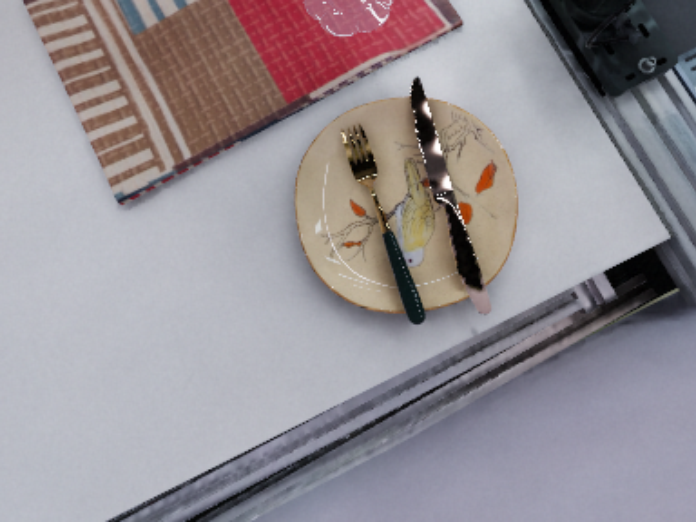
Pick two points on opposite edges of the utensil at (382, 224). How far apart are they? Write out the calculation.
Real size ~ 15.7 cm
Edges: (362, 163), (416, 324)
Apparent size = sqrt((416 - 362)**2 + (324 - 163)**2) = 170 px
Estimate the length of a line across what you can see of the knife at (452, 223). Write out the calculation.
Real size ~ 21.0 cm
Edges: (410, 87), (481, 313)
Apparent size = sqrt((481 - 410)**2 + (313 - 87)**2) = 237 px
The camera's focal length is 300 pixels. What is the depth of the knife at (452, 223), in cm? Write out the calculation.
Depth = focal length * real size / apparent size = 300 * 21.0 / 237 = 26.6 cm
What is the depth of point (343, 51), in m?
0.31
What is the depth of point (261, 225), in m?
0.30
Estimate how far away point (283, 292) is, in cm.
29.0
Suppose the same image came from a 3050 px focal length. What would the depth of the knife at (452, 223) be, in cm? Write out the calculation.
Depth = focal length * real size / apparent size = 3050 * 21.0 / 237 = 270.3 cm
